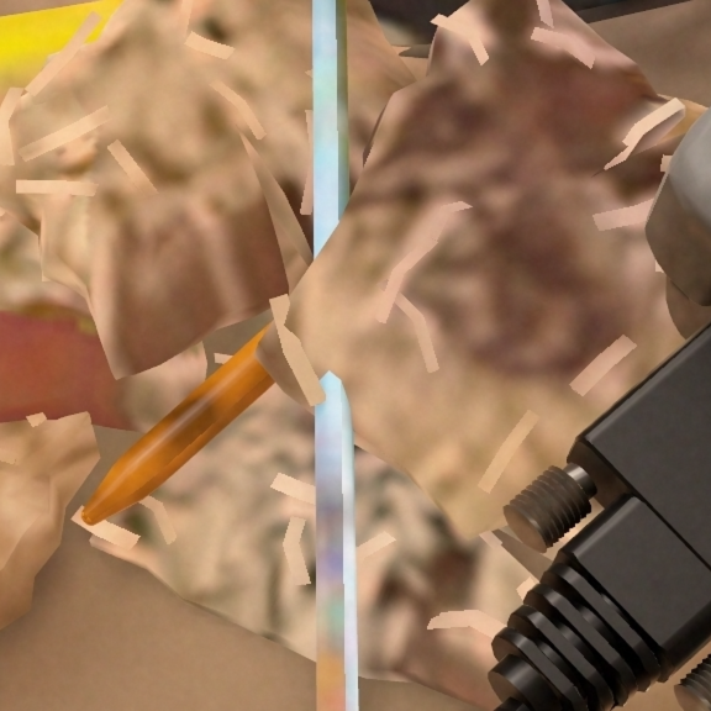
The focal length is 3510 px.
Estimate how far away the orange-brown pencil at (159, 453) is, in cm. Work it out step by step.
Actual span ≈ 3.8 cm
Endpoints: (84, 521), (260, 364)
Span in the image = sqrt((260 - 84)^2 + (521 - 364)^2) = 236 px
Distance = focal length * actual span / span in the image = 3510 * 3.8 / 236 = 56.5 cm
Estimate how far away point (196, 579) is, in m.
0.564
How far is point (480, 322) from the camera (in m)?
0.554
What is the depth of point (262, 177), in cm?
59.1
